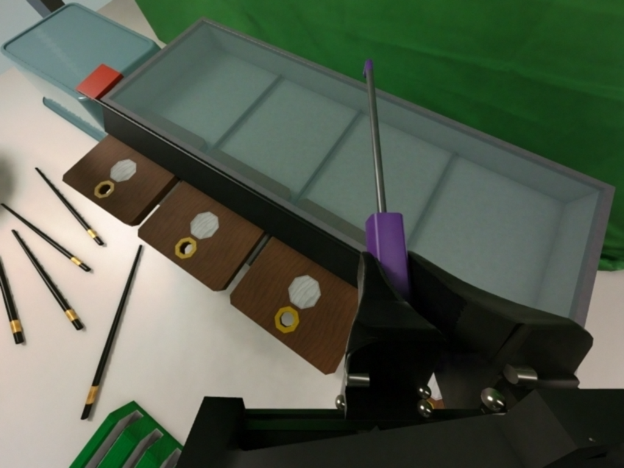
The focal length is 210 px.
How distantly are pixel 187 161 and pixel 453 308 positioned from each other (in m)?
0.267

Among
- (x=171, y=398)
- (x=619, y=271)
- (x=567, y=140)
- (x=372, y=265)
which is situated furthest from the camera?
(x=619, y=271)

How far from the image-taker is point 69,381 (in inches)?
11.31

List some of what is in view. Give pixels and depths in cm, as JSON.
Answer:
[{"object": "chopstick", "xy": [92, 399], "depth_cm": 27.6}, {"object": "board", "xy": [124, 196], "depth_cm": 23.9}]

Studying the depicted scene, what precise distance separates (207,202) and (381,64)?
288 mm

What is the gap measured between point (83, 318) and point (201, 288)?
179 mm

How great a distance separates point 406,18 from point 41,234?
62.2 cm

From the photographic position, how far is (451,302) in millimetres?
80

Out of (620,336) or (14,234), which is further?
(14,234)

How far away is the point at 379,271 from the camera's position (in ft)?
0.313

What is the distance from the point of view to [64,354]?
0.298 metres

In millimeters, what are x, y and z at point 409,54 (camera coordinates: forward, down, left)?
(250, -218, -118)

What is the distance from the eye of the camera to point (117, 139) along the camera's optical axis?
0.265m

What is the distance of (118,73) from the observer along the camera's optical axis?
0.860ft

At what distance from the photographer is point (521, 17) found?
0.183 metres

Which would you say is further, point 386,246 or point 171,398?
point 171,398

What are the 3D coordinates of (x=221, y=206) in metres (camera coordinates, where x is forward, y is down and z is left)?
(0.232, -0.031, 0.102)

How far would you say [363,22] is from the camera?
24.9 centimetres
